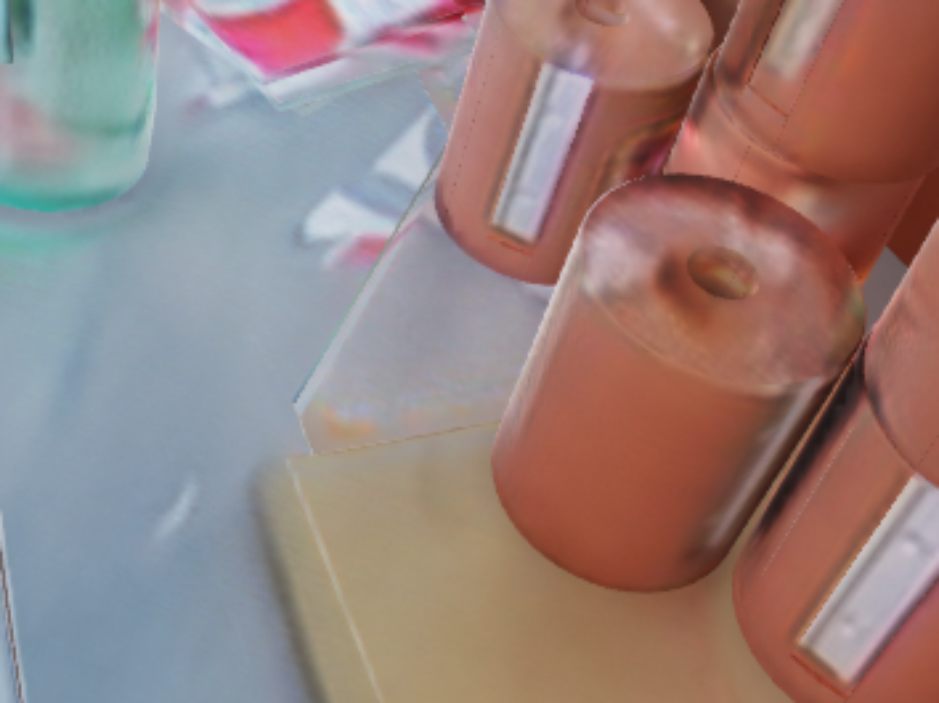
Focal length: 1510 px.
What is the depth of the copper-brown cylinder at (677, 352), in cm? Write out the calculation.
Physical span: about 12.5 cm
Edges: (546, 558), (775, 199)
Span in the image = sqrt((775 - 546)^2 + (558 - 199)^2) = 426 px
Distance = focal length * physical span / span in the image = 1510 * 12.5 / 426 = 44.3 cm
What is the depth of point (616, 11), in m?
0.532
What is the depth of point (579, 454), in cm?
42.1
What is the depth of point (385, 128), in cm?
59.2
